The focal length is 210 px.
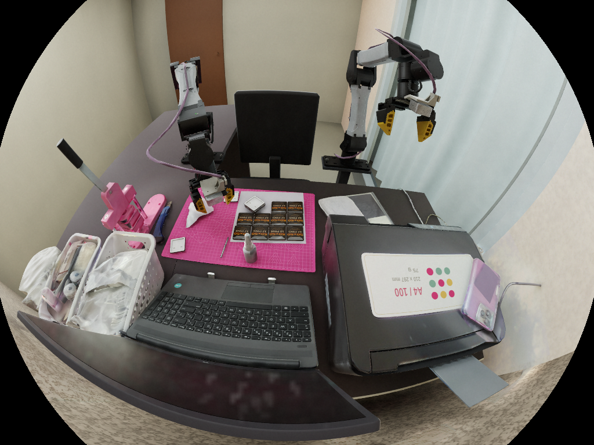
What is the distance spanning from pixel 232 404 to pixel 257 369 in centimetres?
18.0

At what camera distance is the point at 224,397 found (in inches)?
4.70

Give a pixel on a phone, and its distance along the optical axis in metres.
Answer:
[480,292], 0.309 metres

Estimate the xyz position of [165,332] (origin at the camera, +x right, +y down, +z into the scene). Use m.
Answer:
(-0.244, 0.205, 0.301)

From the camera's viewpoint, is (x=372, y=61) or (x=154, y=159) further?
(x=372, y=61)

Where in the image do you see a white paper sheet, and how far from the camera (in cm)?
(265, 196), 70.6 cm

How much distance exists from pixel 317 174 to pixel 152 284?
5.868 feet

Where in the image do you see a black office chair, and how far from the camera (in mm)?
(288, 128), 993 mm

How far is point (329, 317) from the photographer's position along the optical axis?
1.420 ft

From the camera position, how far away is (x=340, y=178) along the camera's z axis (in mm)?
895

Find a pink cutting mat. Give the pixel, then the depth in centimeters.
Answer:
(214, 236), 59.1 centimeters

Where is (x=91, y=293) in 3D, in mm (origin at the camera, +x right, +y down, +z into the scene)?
(-501, 173, 318)

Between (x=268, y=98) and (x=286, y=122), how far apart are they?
15.4 cm

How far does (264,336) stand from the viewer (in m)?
0.34

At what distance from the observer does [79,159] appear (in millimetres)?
280

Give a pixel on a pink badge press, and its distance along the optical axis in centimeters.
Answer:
(117, 219), 44.4 centimeters

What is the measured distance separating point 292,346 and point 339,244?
0.672ft

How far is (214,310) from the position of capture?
15.23 inches

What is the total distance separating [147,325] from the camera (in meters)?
0.30

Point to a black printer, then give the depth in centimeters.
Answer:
(419, 316), 29.9 centimeters

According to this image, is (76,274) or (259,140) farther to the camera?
(259,140)

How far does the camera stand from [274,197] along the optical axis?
0.70 metres

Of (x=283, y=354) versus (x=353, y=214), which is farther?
(x=353, y=214)
